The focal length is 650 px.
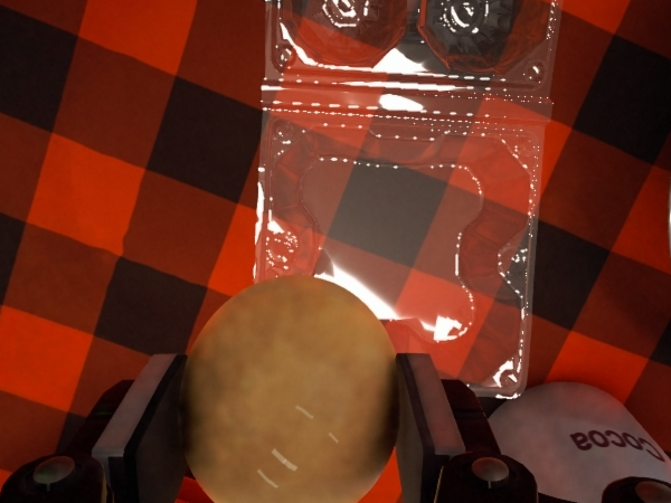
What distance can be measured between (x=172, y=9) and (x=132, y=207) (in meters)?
0.083

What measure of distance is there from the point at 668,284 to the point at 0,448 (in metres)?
0.319

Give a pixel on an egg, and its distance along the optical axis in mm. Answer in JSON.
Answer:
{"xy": [319, 395], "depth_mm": 106}

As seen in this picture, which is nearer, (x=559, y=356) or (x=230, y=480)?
(x=230, y=480)

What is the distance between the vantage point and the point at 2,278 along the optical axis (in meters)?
0.286

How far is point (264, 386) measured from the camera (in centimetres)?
10.6

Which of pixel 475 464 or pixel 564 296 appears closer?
pixel 475 464

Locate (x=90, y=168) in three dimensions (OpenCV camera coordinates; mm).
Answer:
(-103, -35, 275)

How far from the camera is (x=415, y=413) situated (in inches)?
4.05

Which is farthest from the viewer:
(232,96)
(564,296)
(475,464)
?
(564,296)

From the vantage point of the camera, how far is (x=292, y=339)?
112mm

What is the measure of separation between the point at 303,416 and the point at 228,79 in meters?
0.194

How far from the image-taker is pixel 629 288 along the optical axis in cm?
29.5

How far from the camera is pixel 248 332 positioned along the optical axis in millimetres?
114

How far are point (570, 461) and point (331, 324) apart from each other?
0.575ft

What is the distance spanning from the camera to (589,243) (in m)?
0.289

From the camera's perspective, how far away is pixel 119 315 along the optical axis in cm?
29.3

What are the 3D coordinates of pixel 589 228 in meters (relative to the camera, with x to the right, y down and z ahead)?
(0.112, -0.010, 0.287)
